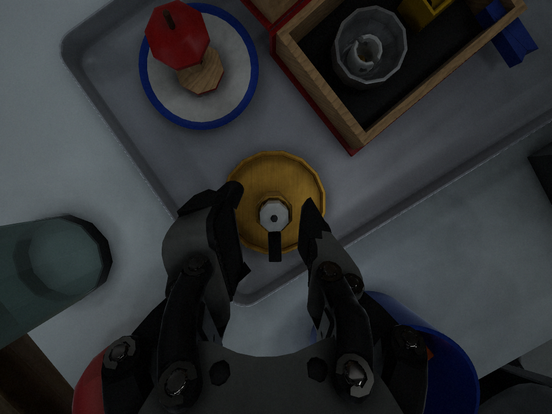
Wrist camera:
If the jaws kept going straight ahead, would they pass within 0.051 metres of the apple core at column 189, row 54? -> no
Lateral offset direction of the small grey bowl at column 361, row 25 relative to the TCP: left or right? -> I'm going with right.
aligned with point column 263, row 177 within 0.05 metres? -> yes
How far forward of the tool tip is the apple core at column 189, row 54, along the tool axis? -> It's 0.073 metres.
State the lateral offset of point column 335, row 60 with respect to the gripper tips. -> Approximately 0.051 metres right.
